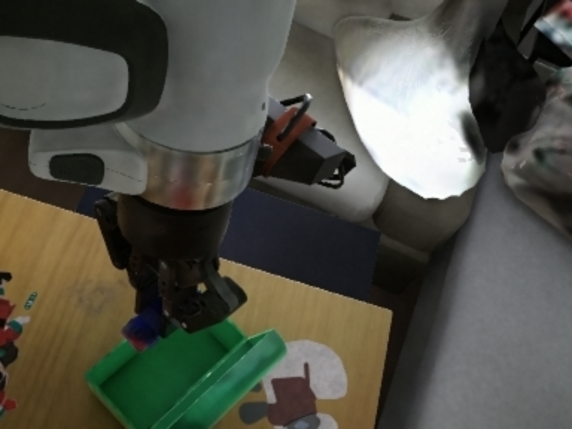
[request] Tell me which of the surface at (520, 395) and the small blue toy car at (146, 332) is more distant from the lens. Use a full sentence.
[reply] Between the surface at (520, 395) and the small blue toy car at (146, 332), the object deeper in the scene is the surface at (520, 395).
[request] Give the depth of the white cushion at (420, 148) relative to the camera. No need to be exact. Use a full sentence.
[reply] The white cushion at (420, 148) sits 1.4 m from the camera.
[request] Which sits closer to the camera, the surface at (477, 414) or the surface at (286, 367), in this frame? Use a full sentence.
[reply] Comparing how far the surface at (477, 414) and the surface at (286, 367) are from the camera, the nearer is the surface at (286, 367).
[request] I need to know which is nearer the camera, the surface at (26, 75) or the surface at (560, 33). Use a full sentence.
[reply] Of the surface at (26, 75) and the surface at (560, 33), the one in front from the camera's view is the surface at (26, 75).
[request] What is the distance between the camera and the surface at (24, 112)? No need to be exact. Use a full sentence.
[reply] The distance from the camera to the surface at (24, 112) is 0.3 m.
